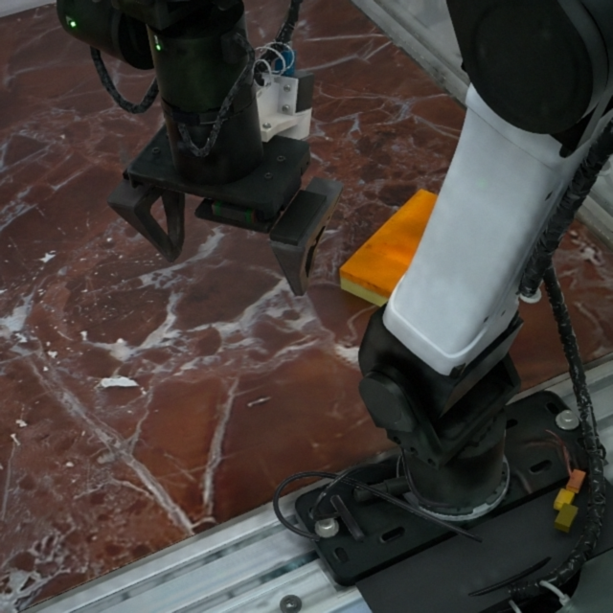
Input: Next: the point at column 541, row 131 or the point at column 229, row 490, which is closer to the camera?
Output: the point at column 541, row 131
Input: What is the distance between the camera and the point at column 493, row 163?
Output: 53.9 centimetres
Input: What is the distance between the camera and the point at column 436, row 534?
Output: 73.5 centimetres
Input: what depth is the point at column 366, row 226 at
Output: 97.0 centimetres
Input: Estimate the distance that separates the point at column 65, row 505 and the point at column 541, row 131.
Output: 44.4 centimetres
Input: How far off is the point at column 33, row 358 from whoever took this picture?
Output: 88.1 centimetres
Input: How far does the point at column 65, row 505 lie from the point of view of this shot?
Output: 78.3 centimetres
